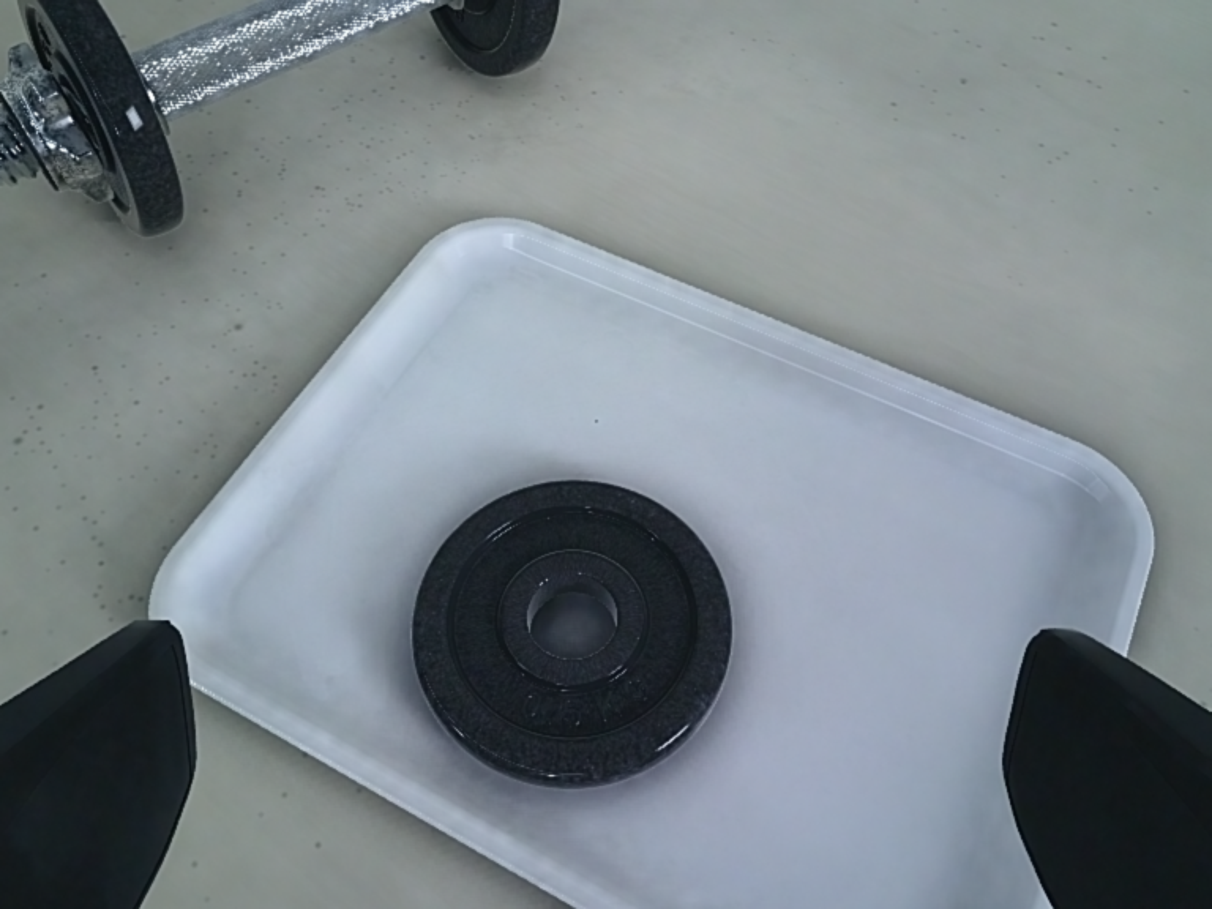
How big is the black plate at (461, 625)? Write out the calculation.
True size ≈ 9.1 cm
Opposite edges: (460, 746), (684, 521)
Size in pixels = sqrt((684 - 460)^2 + (746 - 521)^2) = 317 px
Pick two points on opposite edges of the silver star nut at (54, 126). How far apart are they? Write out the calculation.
True size ≈ 1.9 cm
Opposite edges: (26, 144), (77, 113)
Size in pixels = sqrt((77 - 26)^2 + (144 - 113)^2) = 60 px
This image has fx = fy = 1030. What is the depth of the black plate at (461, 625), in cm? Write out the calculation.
Distance from the camera = focal length * true size / size in pixels = 1030 * 9.1 / 317 = 29.6 cm
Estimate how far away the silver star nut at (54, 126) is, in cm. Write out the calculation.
Distance from the camera = focal length * true size / size in pixels = 1030 * 1.9 / 60 = 32.6 cm
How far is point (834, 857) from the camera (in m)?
0.27
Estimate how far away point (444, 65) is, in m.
0.45
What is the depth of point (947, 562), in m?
0.32
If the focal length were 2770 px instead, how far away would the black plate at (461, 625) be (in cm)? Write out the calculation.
Distance from the camera = focal length * true size / size in pixels = 2770 * 9.1 / 317 = 79.5 cm
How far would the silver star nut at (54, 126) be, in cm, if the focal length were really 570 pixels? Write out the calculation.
Distance from the camera = focal length * true size / size in pixels = 570 * 1.9 / 60 = 18.1 cm
